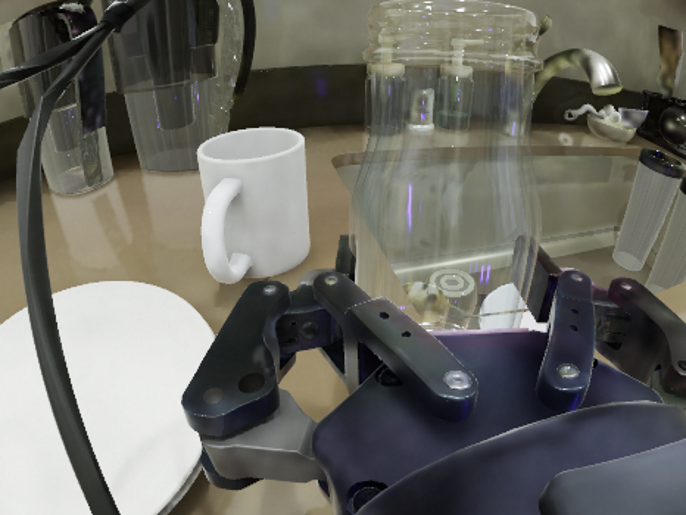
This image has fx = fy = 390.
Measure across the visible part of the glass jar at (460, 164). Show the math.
Real span ~ 5.6 cm
Opposite edges: (362, 164), (532, 165)
Apparent span = sqrt((532 - 362)**2 + (165 - 164)**2) = 170 px
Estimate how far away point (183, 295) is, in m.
0.277
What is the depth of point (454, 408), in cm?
7.1
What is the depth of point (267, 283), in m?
0.119
